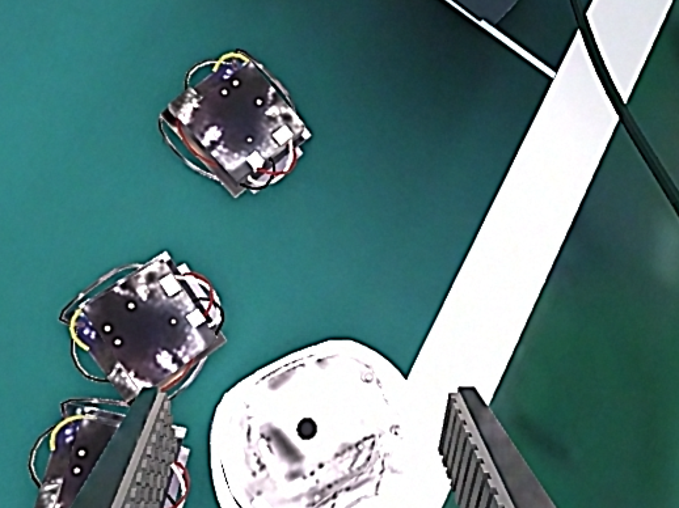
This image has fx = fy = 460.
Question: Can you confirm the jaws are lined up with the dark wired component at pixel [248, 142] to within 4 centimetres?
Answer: No

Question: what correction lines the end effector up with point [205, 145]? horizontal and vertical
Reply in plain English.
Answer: Slide 4.4 centimetres left and 5.6 centimetres up.

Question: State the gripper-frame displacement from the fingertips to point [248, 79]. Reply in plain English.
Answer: Shift 2.6 centimetres left, 8.2 centimetres up and 12.4 centimetres forward.

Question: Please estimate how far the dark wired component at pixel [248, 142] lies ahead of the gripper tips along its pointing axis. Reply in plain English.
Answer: 10.8 centimetres along the approach axis.

